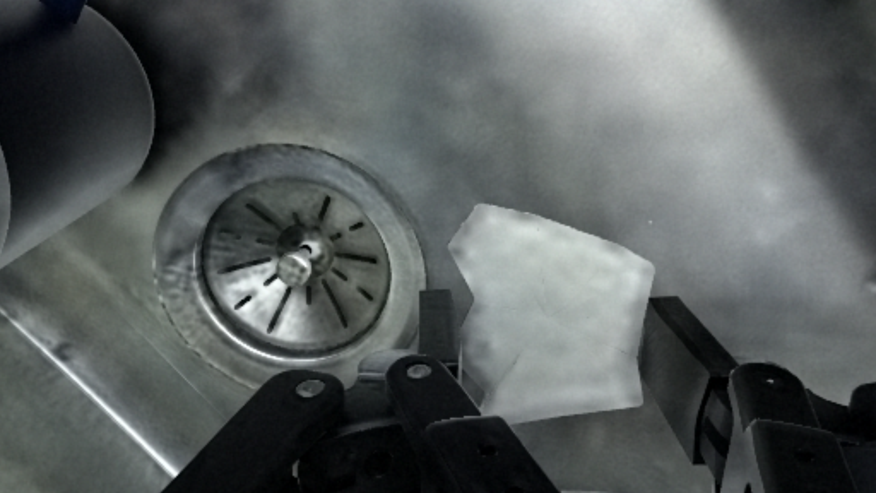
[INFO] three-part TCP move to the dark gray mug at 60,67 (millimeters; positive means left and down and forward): (144, -56, 70)
